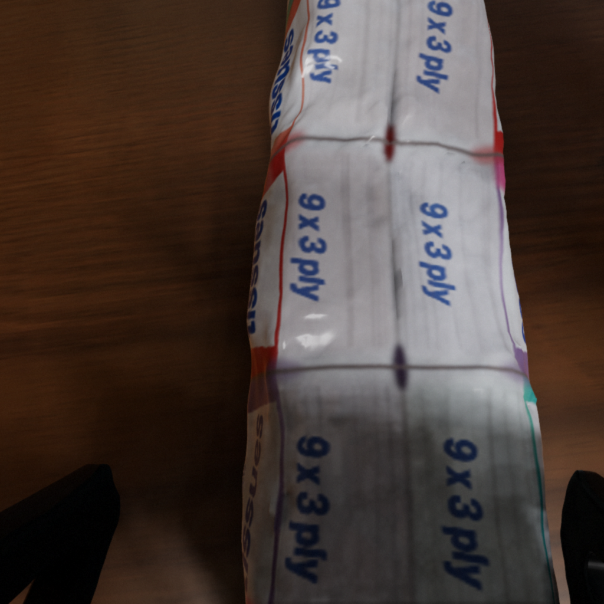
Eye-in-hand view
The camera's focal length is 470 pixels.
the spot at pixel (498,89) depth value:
199 millimeters
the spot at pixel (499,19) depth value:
210 millimeters
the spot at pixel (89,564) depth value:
90 millimeters
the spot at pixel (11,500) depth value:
162 millimeters
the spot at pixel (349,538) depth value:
87 millimeters
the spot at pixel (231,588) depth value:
150 millimeters
